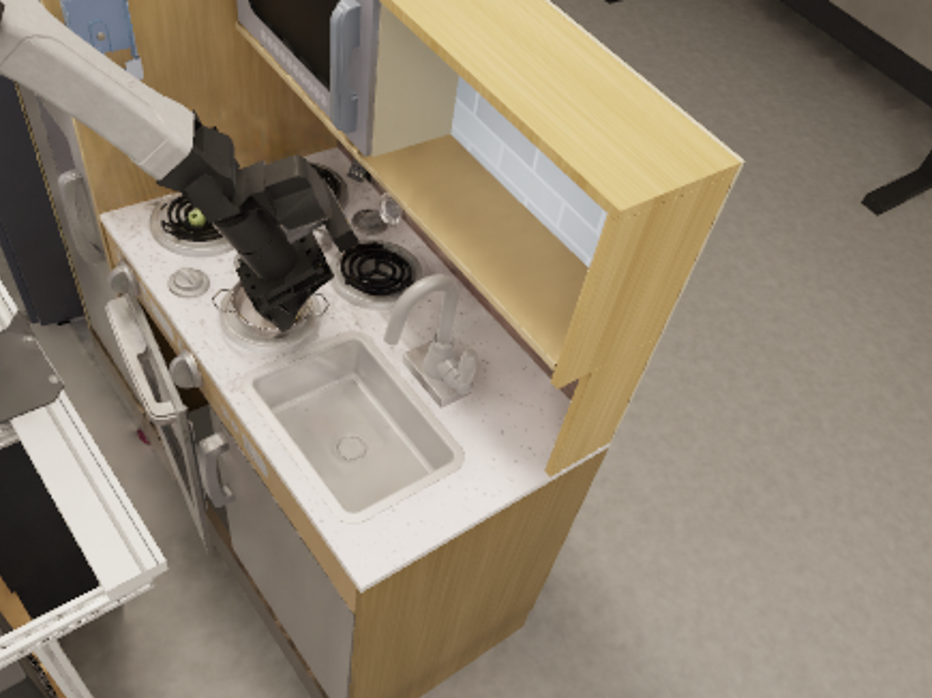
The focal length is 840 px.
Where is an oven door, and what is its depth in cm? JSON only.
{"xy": [168, 418], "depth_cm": 117.8}
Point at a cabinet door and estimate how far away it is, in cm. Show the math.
Position in the image: (328, 619)
Edges: (201, 439), (351, 671)
Apparent span = √((351 - 201)² + (671 - 439)²) = 276 px
True span ≈ 38.0 cm
Distance from the camera = focal length × true span / apparent span = 840 × 38.0 / 276 = 115.7 cm
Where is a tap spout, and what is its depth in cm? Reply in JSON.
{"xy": [446, 335], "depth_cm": 105.9}
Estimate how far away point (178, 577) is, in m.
1.541
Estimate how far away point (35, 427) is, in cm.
90.9
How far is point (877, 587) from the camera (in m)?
1.820
